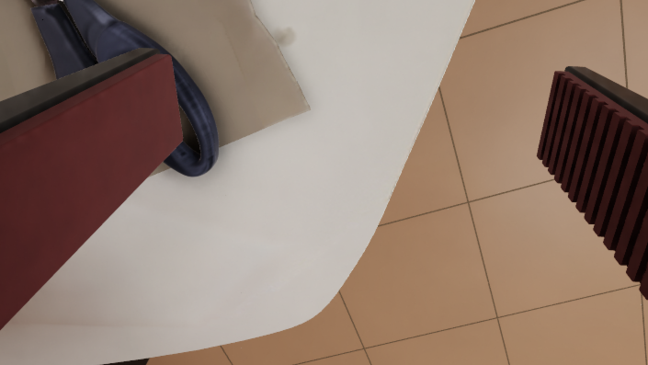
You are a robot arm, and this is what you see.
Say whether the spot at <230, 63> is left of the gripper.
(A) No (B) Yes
B
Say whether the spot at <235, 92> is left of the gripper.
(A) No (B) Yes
B
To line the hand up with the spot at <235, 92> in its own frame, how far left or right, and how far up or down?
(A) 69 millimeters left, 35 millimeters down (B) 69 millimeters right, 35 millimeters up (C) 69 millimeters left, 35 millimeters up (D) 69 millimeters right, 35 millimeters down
A
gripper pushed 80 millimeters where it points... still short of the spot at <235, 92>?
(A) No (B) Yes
B
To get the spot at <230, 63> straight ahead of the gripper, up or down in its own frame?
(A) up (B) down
B
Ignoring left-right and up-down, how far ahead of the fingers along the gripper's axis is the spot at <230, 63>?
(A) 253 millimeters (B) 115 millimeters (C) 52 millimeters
B
